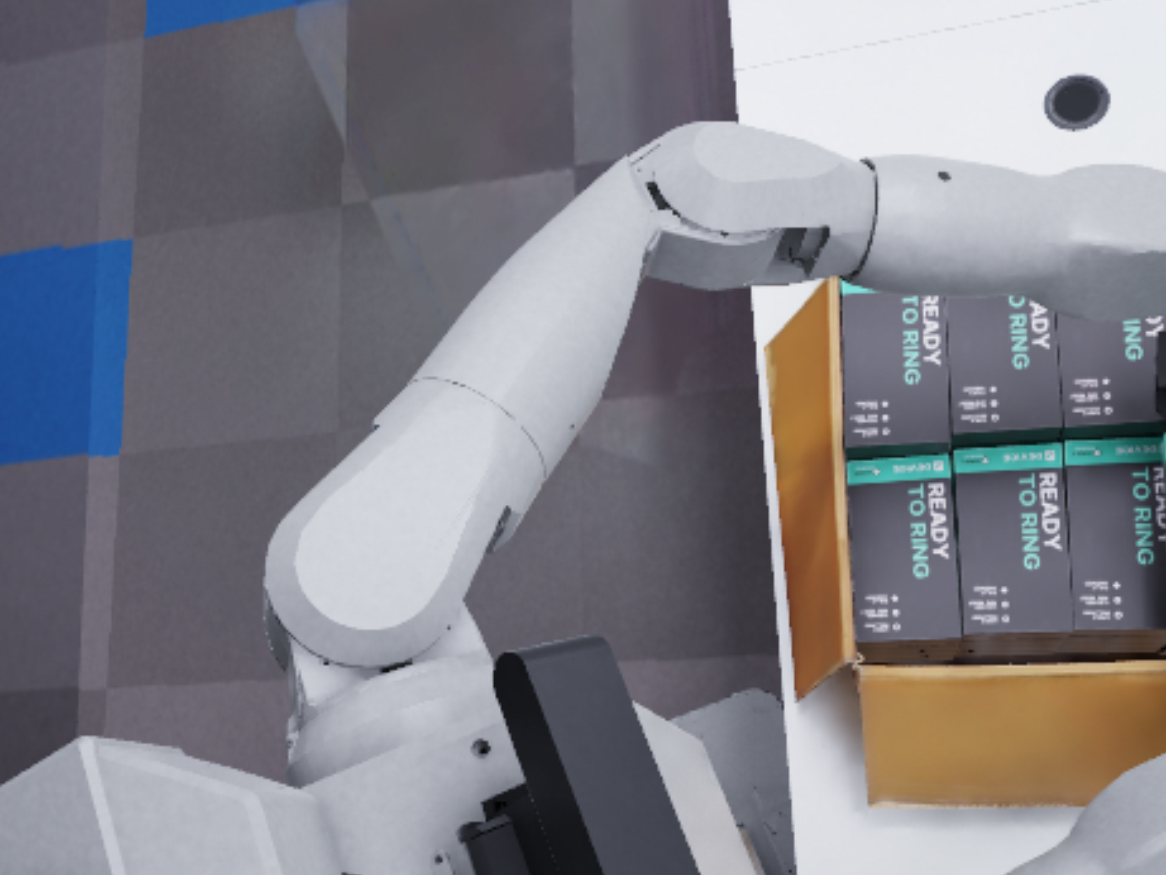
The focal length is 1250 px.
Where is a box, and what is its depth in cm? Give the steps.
Position in the image: (894, 560)
Endpoints: (898, 458), (909, 644)
Size in the image = √((909 - 898)² + (644 - 458)²) = 186 px
True size ≈ 20.0 cm
Depth = focal length · true size / size in the image = 1250 · 20.0 / 186 = 134.4 cm
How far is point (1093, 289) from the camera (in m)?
0.977
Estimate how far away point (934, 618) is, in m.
1.288
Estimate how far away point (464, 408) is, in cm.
79.1
